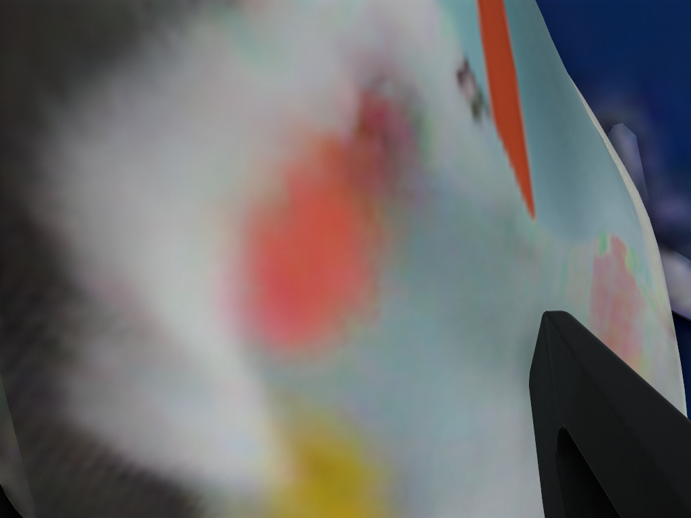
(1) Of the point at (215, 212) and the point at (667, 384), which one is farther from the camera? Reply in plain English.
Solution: The point at (667, 384) is more distant.
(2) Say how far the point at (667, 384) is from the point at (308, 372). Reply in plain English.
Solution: Approximately 8.5 cm.
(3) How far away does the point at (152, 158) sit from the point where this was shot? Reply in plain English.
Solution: It's 6.6 cm away.
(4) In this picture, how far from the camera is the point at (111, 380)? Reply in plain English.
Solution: Maybe 7.0 cm.
